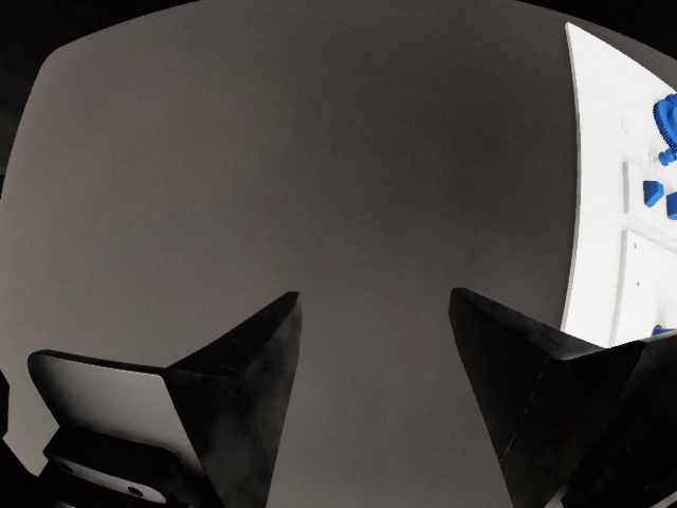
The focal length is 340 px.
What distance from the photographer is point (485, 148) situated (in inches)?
8.85

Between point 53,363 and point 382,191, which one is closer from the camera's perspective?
point 53,363

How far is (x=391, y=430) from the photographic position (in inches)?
7.73

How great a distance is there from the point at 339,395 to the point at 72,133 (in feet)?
1.044

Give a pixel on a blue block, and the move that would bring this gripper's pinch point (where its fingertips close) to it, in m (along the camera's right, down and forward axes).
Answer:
[655, 188], offset (0.247, -0.070, 0.081)

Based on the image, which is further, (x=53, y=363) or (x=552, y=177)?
(x=552, y=177)

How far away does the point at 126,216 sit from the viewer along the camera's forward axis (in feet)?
0.722

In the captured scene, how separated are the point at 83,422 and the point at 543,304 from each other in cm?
24.9

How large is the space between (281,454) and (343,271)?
0.128 meters

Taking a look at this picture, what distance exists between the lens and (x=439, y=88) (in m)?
0.233

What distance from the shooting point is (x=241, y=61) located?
23.9 cm

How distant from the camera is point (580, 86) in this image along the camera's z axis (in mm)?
229

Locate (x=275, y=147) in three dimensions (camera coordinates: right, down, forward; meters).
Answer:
(-0.044, -0.074, 0.226)

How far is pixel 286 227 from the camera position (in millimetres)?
217

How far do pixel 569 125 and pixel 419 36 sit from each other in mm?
149

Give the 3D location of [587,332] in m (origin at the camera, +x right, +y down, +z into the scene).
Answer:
(0.181, 0.057, 0.197)

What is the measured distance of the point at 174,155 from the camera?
22.7cm

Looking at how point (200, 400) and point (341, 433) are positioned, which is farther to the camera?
point (341, 433)
